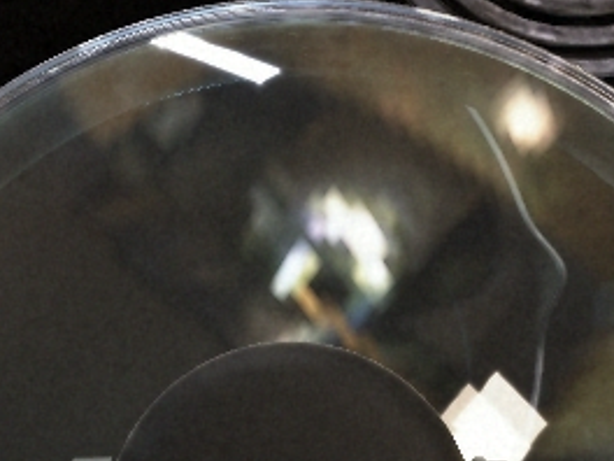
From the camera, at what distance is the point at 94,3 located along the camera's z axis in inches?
13.74

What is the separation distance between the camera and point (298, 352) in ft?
0.58

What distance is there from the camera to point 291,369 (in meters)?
0.17

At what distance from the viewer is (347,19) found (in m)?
0.24

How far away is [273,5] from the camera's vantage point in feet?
0.79

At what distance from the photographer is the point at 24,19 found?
347 millimetres

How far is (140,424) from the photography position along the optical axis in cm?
17.5
